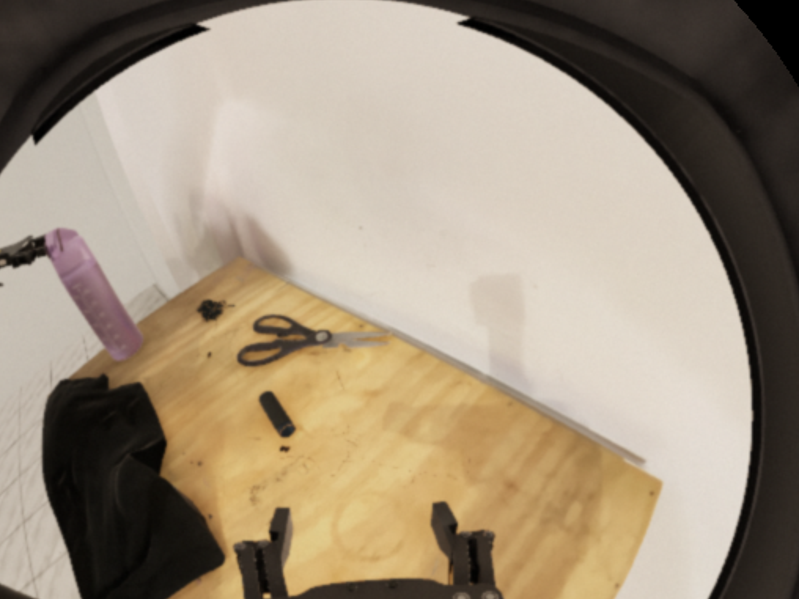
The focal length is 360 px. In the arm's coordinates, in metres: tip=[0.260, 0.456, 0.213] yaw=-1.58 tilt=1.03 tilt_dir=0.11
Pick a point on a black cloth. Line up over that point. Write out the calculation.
Black cloth: at (140, 529)
Where the gripper would land: (386, 567)
Error right in the image ~ -0.237 m
Error up in the image ~ 0.027 m
Image right, in the arm's axes = (cos(yaw), sin(yaw)) = (cos(-1.58), sin(-1.58)) = (-0.009, -1.000)
Image up, in the arm's axes = (-sin(yaw), cos(yaw)) = (1.000, -0.009)
Move = error right * image right + error up * image up = -0.237 * (-0.009, -1.000) + 0.027 * (1.000, -0.009) = (0.029, 0.237) m
New position = tip + move = (0.260, 0.456) + (0.029, 0.237) = (0.289, 0.693) m
Distance to move = sqrt(0.029**2 + 0.237**2) = 0.239 m
Already lined up (within 0.02 m)? 0.239 >= 0.02, so no
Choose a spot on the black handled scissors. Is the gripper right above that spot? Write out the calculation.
Black handled scissors: at (302, 330)
Where the gripper would land: (386, 567)
Error right in the image ~ -0.086 m
Error up in the image ~ 0.310 m
Image right, in the arm's axes = (cos(yaw), sin(yaw)) = (cos(-1.58), sin(-1.58)) = (-0.009, -1.000)
Image up, in the arm's axes = (-sin(yaw), cos(yaw)) = (1.000, -0.009)
Move = error right * image right + error up * image up = -0.086 * (-0.009, -1.000) + 0.310 * (1.000, -0.009) = (0.311, 0.083) m
New position = tip + move = (0.260, 0.456) + (0.311, 0.083) = (0.571, 0.539) m
Distance to move = sqrt(0.311**2 + 0.083**2) = 0.322 m
Lined up (within 0.02 m)? 0.322 >= 0.02, so no
